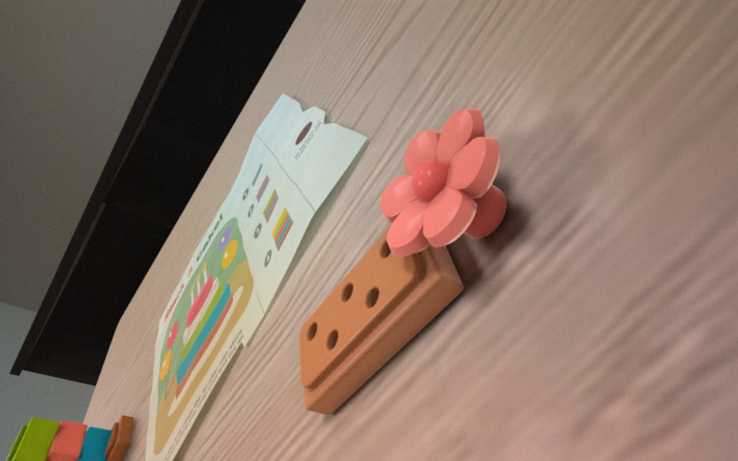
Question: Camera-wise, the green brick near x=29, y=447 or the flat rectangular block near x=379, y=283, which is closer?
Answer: The flat rectangular block.

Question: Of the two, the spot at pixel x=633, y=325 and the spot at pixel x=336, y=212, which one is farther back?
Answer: The spot at pixel x=336, y=212.

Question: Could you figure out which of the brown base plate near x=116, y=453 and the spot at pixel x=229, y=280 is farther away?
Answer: The brown base plate near x=116, y=453.

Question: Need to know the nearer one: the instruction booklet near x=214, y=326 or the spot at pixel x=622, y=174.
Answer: The spot at pixel x=622, y=174.

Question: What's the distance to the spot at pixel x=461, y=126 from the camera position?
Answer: 11.1 centimeters.

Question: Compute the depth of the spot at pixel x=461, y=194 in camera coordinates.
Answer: 10.2 centimeters.

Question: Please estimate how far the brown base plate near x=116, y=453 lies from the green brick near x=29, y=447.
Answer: 5.6 centimeters.

